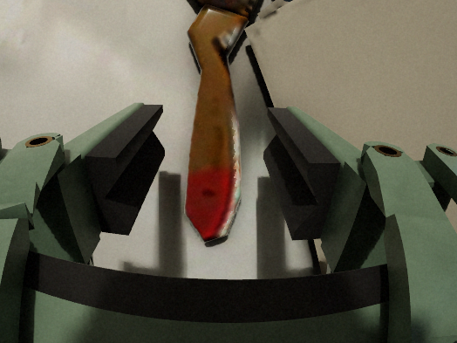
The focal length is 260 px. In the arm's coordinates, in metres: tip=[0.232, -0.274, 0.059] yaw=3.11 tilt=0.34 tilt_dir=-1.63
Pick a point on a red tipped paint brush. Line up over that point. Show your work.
Red tipped paint brush: at (215, 199)
Where the gripper would land: (214, 132)
Error right in the picture ≈ 0.001 m
Error up in the picture ≈ -0.033 m
Picture right, in the arm's axes = (cos(yaw), sin(yaw)) = (cos(3.11), sin(3.11)) = (-1.000, 0.032)
Picture up, in the arm's axes = (-sin(yaw), cos(yaw)) = (-0.032, -1.000)
Move = error right × picture right + error up × picture up = 0.001 × (-1.000, 0.032) + (-0.033) × (-0.032, -1.000) = (0.000, 0.033) m
Target = tip + move = (0.232, -0.274) + (0.000, 0.033) = (0.232, -0.241) m
Distance to move = √(0.000² + 0.033²) = 0.033 m
Lined up before the move (within 0.02 m)? 0.033 ≥ 0.02, so no
